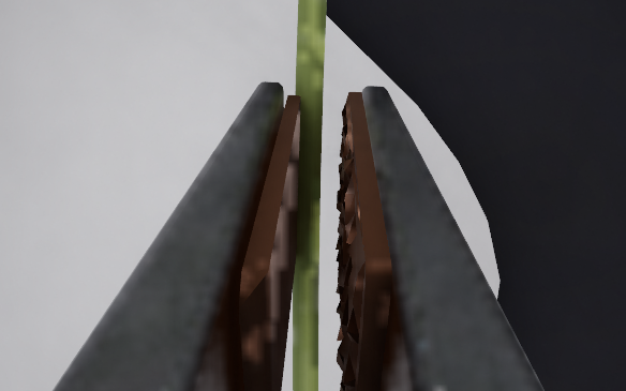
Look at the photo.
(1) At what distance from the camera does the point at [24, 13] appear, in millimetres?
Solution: 182 millimetres.
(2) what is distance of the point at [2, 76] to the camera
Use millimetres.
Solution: 183 millimetres.
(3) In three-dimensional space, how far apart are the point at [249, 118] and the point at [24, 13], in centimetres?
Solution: 16 centimetres.
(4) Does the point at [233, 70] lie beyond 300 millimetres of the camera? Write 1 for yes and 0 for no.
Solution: 0
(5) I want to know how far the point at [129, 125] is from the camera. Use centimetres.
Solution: 18 centimetres.
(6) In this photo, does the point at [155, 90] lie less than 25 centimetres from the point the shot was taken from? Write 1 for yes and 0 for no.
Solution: 1
